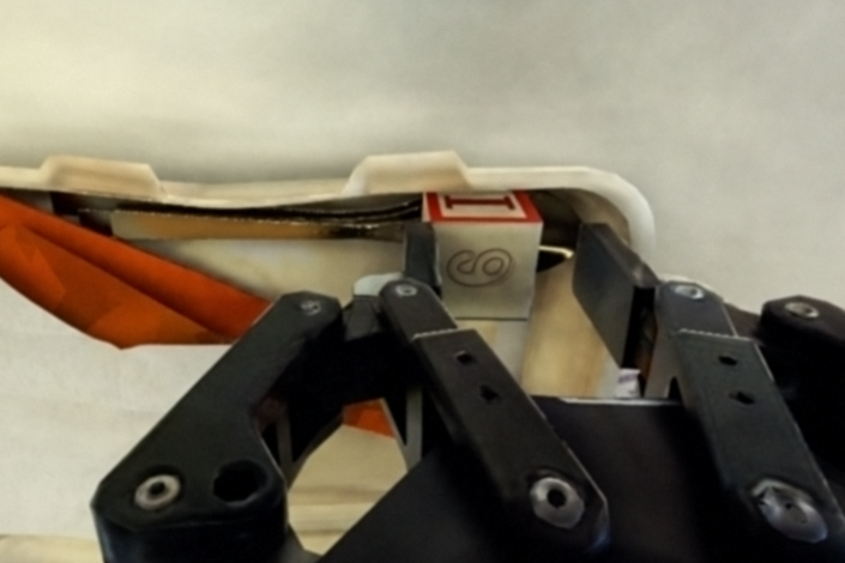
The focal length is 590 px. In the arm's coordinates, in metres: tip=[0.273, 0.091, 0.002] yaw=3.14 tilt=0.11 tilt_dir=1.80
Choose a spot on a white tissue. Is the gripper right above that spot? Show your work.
White tissue: at (32, 413)
Spot straight below the gripper: (484, 219)
Gap right in the picture ≈ -0.153 m
Gap up in the picture ≈ -0.066 m
Picture right, in the arm's axes = (cos(yaw), sin(yaw)) = (cos(3.14), sin(3.14)) = (-1.000, 0.002)
Picture up, in the arm's axes = (-sin(yaw), cos(yaw)) = (-0.002, -1.000)
Move = gap right × picture right + gap up × picture up = -0.153 × (-1.000, 0.002) + (-0.066) × (-0.002, -1.000) = (0.153, 0.066) m
Target = tip + move = (0.273, 0.091) + (0.153, 0.066) = (0.426, 0.157) m
Distance to move = √(0.153² + 0.066²) = 0.167 m
Lined up (within 0.02 m)? 0.167 ≥ 0.02, so no
